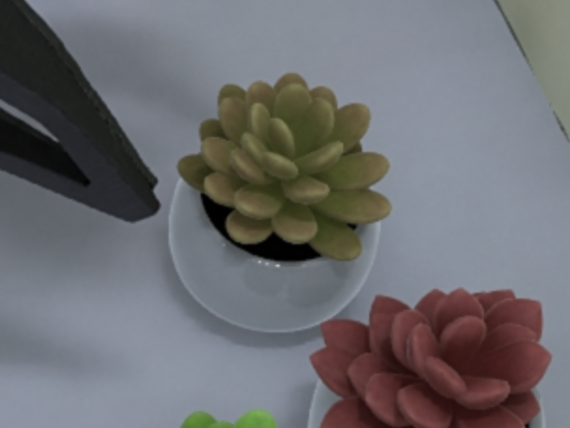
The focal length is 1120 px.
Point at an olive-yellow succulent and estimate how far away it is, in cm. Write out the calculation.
Location: (267, 201)
Edge pixels: (226, 320), (331, 90)
Size in the image = √((331 - 226)² + (320 - 90)²) = 253 px
Real size ≈ 7.4 cm
Depth = focal length · real size / size in the image = 1120 · 7.4 / 253 = 32.8 cm
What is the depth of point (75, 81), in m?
0.231
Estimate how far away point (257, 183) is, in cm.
30.4
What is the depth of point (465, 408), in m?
0.276
